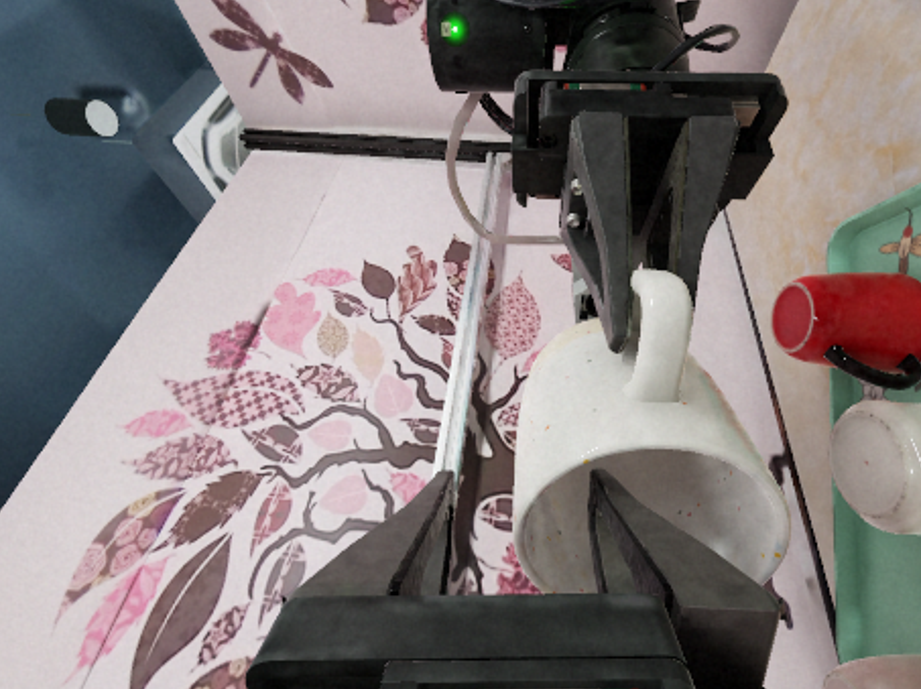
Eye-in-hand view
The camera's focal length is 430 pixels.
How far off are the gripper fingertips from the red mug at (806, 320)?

Something like 32.8 cm.

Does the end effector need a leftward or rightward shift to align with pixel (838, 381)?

I'd say right.

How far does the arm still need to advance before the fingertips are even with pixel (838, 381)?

Pixel (838, 381): 25.5 cm.

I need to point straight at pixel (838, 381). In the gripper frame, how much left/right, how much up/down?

Shift 31.7 cm to the right and 7.9 cm down.

